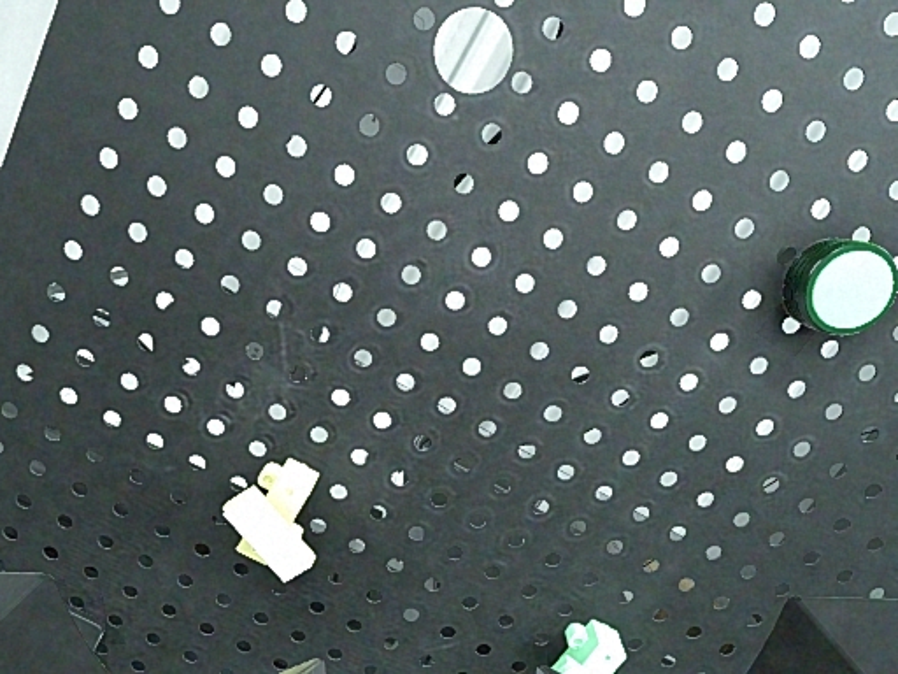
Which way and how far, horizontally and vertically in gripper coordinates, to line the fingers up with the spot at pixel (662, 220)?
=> 69 mm right; 111 mm up
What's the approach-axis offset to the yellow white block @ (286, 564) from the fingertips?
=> 38 mm
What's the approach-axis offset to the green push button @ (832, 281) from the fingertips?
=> 47 mm
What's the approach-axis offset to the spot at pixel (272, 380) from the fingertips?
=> 59 mm
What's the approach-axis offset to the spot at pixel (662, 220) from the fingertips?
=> 60 mm
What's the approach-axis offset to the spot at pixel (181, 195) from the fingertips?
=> 62 mm
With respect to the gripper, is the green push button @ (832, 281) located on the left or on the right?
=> right
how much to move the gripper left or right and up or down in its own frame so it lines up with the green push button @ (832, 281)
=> 115 mm right; 95 mm up
